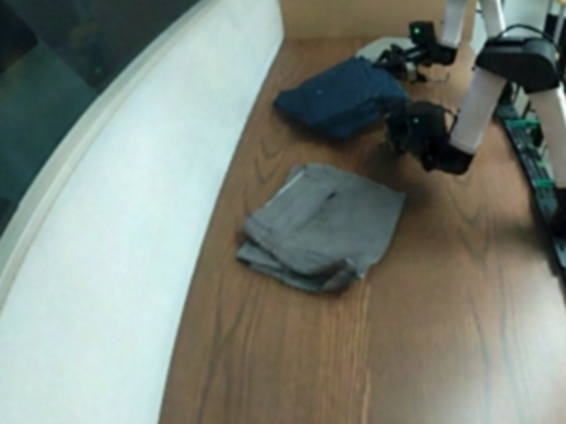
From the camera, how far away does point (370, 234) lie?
2.176ft

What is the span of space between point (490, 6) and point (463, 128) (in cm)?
45.1

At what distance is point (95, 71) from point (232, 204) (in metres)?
0.444

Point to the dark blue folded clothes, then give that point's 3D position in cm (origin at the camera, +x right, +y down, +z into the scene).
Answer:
[334, 99], at (12.6, -28.8, 87.4)

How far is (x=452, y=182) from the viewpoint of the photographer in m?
0.743

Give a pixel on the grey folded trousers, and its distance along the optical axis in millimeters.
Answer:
(351, 235), 671 millimeters

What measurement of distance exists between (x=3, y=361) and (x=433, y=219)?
74.6 centimetres

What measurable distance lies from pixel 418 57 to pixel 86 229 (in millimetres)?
923

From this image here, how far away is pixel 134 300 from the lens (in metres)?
0.512

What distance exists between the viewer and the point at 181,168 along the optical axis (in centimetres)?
67.7

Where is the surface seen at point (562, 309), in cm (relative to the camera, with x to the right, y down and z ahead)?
(50.7, 17.9, 49.0)

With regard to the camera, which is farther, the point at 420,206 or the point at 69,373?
the point at 420,206

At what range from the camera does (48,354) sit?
0.330 m

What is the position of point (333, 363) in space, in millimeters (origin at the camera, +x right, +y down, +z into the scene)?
(76, 246, 538)

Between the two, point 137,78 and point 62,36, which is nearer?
point 62,36

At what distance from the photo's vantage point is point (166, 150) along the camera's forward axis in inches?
24.42

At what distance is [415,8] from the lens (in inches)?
47.83

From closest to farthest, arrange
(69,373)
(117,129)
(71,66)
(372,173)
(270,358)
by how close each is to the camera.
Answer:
(69,373)
(71,66)
(117,129)
(270,358)
(372,173)

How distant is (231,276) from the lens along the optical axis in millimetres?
690
